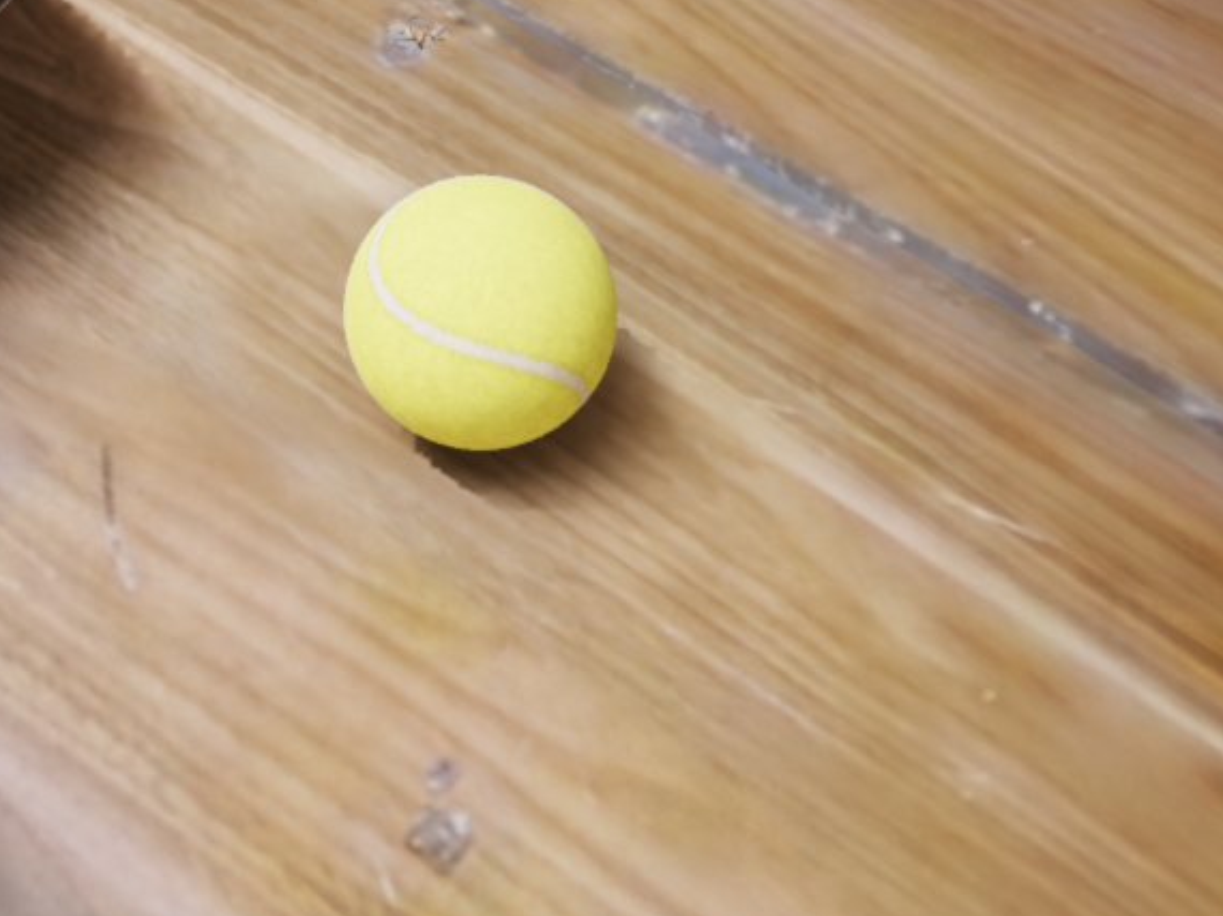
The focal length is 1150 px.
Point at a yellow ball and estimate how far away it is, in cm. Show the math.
Position in the image: (522, 320)
Edges: (384, 215), (578, 409)
Apparent size = √((578 - 384)² + (409 - 215)²) = 274 px
Real size ≈ 6.2 cm
Depth = focal length × real size / apparent size = 1150 × 6.2 / 274 = 26.0 cm
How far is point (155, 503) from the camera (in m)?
0.274
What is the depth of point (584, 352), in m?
0.255
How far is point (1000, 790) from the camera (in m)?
0.269
